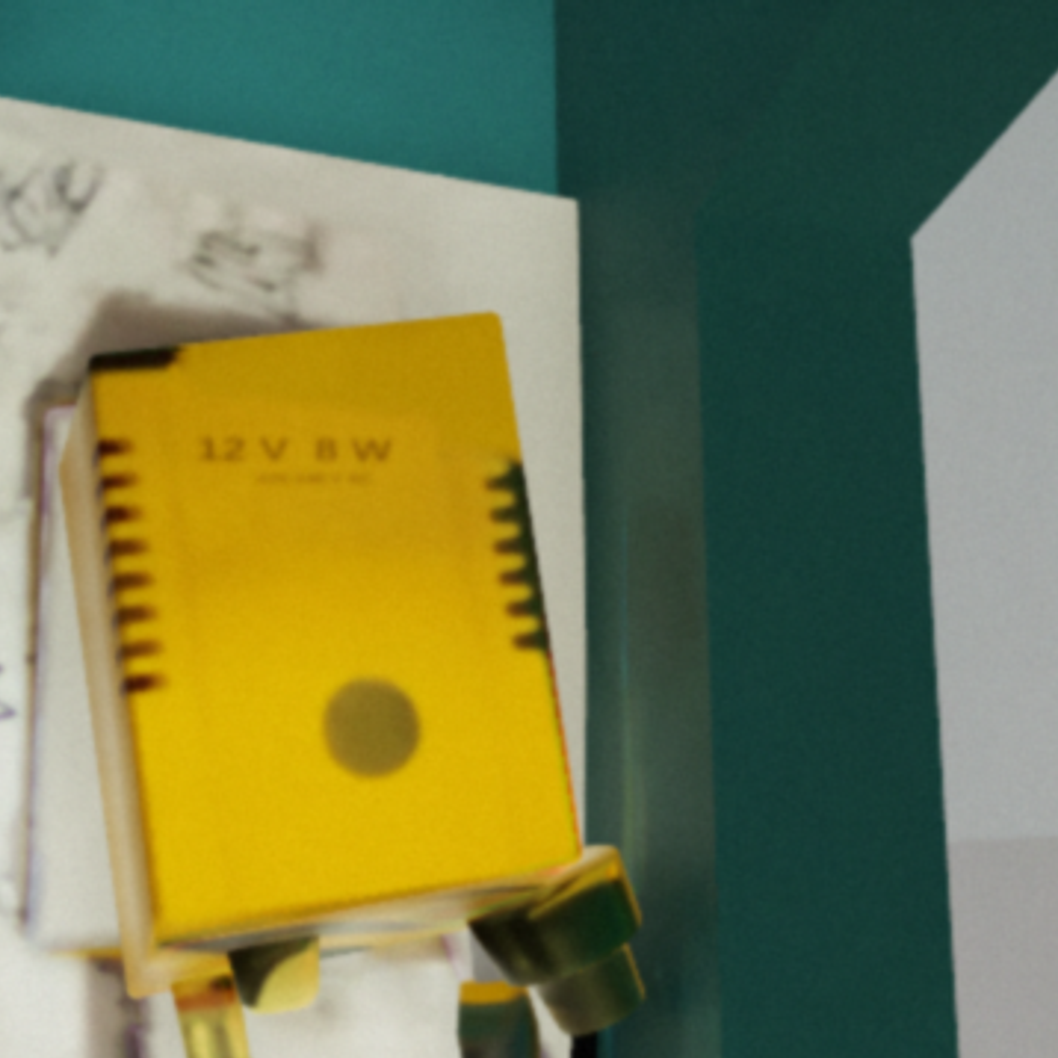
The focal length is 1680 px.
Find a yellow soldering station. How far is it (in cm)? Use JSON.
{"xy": [229, 524], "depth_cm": 22.0}
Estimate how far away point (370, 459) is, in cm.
22.6
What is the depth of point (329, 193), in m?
0.284
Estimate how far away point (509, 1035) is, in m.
0.252
